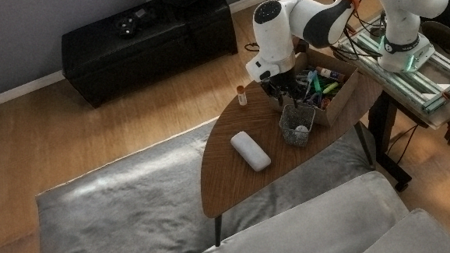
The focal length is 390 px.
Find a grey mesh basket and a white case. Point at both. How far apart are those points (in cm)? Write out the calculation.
Grey mesh basket: pixel (292, 138), depth ≈ 129.5 cm
White case: pixel (238, 140), depth ≈ 128.7 cm
Gap across the image ≈ 18.0 cm
Depth gap = 129.5 − 128.7 = 0.8 cm
Distance = √(gap across the image² + depth gap²) = √(18.0² + 0.8²) = 18.0 cm
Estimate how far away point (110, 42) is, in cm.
265.2
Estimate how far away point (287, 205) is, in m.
1.656
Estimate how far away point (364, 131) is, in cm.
184.8
